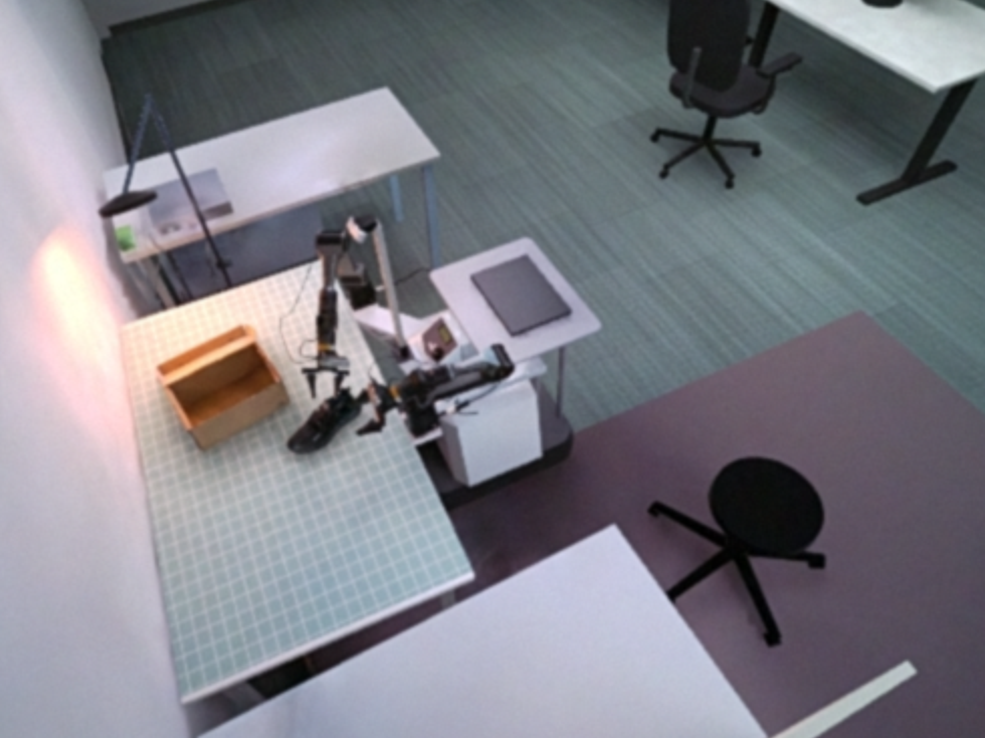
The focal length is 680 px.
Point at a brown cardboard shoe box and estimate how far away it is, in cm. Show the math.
Pixel: (234, 366)
Edge pixels: (177, 410), (269, 360)
Span in pixels = √((269 - 177)² + (410 - 360)²) = 105 px
Actual span ≈ 34.8 cm
Distance from the camera = focal length × actual span / span in pixels = 680 × 34.8 / 105 = 225.4 cm
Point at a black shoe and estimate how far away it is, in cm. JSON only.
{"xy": [308, 439], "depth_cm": 207.7}
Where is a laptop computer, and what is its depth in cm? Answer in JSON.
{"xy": [515, 306], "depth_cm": 230.0}
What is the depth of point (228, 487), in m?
2.047
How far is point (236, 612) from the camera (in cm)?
181.3
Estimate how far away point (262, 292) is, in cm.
254.8
